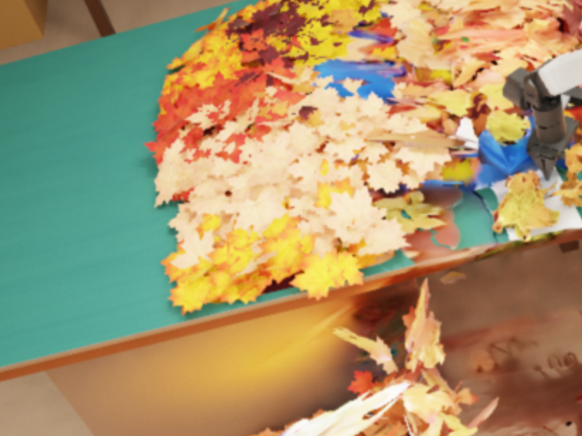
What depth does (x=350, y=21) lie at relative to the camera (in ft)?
7.60

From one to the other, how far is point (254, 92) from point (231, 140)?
151mm

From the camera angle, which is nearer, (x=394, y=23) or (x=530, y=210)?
(x=530, y=210)

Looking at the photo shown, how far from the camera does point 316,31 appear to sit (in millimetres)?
2328

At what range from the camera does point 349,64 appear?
88.59 inches

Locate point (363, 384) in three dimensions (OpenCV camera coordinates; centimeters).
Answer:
(15.8, 36.4, 206.2)

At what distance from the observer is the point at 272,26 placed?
2.40m

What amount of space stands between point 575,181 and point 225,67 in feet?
3.03

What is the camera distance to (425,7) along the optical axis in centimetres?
227.3

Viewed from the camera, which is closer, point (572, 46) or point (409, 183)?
point (409, 183)

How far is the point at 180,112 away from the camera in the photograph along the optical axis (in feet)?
7.48

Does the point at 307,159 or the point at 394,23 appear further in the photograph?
the point at 394,23

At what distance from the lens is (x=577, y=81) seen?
64.22 inches

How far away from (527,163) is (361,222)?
0.36 m

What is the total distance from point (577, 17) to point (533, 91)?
1.601ft

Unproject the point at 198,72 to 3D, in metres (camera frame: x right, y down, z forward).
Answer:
(-0.227, -0.358, 2.340)

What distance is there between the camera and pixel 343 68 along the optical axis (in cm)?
225.0

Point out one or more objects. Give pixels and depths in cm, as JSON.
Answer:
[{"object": "yellow leaf", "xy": [530, 201], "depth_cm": 184.3}, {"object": "large yellow-green leaf", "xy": [511, 184], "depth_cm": 190.0}]
